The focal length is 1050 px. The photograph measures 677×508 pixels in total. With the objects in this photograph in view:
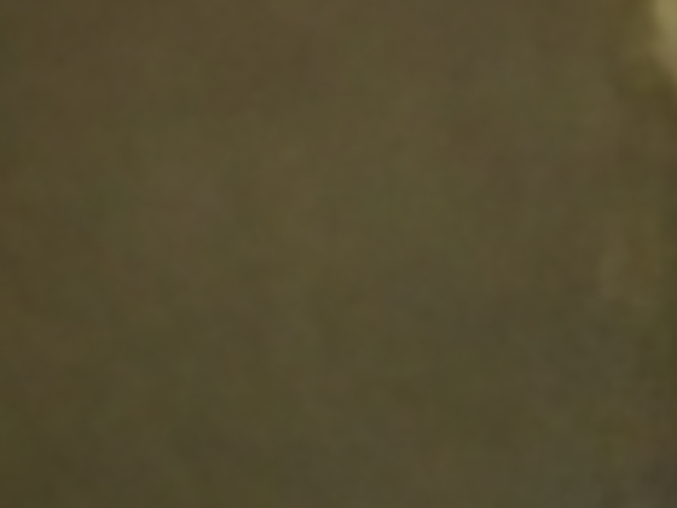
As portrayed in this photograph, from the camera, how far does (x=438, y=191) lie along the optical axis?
0.670 feet

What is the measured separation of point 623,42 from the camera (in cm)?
19.1

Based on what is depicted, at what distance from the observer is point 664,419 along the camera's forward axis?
0.203 metres

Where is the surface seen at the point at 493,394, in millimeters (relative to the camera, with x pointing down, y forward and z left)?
(28, 210, -31)

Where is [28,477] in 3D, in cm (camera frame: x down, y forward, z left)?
(4.9, 23.7, 6.6)

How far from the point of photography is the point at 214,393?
22.3 cm

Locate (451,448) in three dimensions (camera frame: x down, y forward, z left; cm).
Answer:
(4.0, 21.5, -2.3)

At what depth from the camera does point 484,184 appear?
202 mm

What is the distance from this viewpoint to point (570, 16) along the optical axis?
0.192m

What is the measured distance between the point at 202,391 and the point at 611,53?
0.350 ft

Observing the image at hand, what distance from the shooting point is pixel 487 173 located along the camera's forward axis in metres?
0.201

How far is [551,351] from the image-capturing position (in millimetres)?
206

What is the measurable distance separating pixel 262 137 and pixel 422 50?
3.5cm

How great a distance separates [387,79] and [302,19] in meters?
0.019

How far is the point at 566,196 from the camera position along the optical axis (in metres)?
0.199
